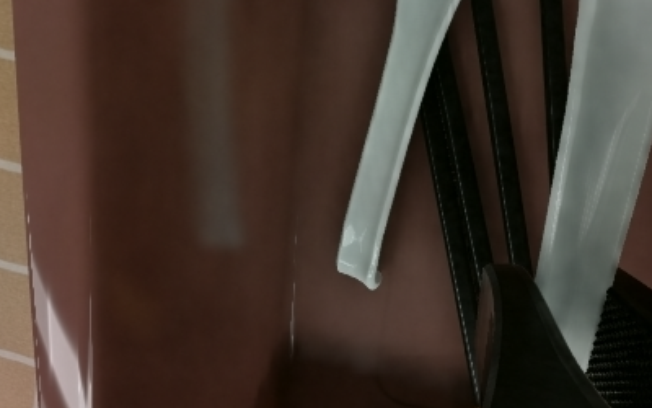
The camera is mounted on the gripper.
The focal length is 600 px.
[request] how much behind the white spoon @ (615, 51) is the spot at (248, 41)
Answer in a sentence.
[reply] Along the optical axis, the spot at (248, 41) is offset behind the white spoon @ (615, 51) by 5.8 cm.
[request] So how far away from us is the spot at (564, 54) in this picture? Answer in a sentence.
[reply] Along the camera's viewing axis, the spot at (564, 54) is 16.2 cm out.
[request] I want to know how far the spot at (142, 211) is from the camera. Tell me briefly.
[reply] The camera depth at the spot at (142, 211) is 12.3 cm.
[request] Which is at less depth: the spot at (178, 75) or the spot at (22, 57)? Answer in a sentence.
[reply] From the camera's viewpoint, the closer of the spot at (178, 75) and the spot at (22, 57) is the spot at (22, 57).
